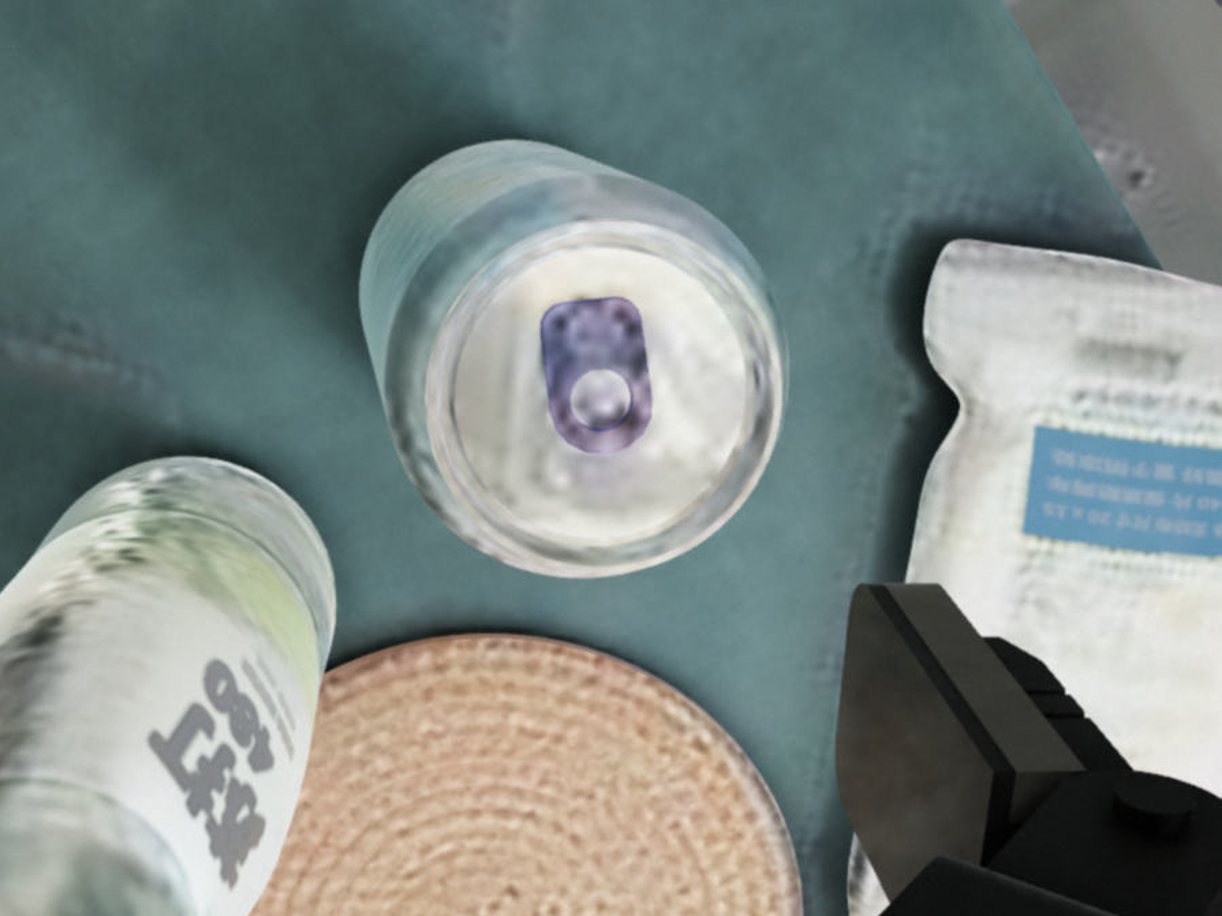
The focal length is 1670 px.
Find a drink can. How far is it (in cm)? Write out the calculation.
Pixel: (561, 421)
Opposite edges: (491, 555), (635, 176)
Span in the image = sqrt((635 - 491)^2 + (555 - 176)^2) = 405 px
Actual span ≈ 6.4 cm
Distance = focal length * actual span / span in the image = 1670 * 6.4 / 405 = 26.4 cm
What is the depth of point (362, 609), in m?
0.387
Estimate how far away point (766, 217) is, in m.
0.371
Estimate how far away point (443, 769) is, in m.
0.392
